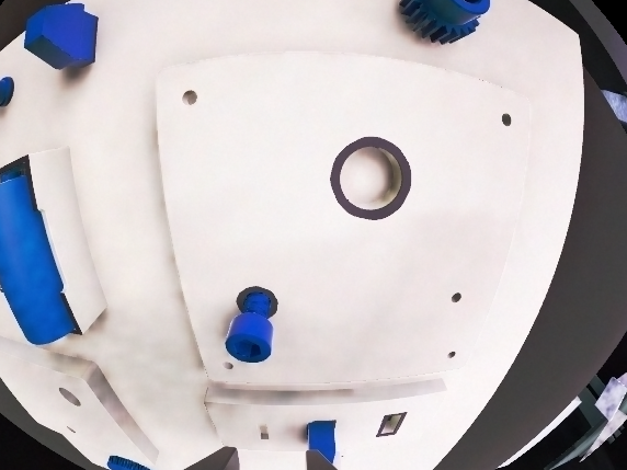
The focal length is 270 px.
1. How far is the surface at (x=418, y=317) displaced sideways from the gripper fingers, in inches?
Probably 2 in to the right.
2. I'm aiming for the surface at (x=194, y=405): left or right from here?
Left, as far as I can tell.
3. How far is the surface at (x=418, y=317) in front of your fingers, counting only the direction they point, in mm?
About 19 mm.
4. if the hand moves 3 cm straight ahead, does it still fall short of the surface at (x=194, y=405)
Yes.
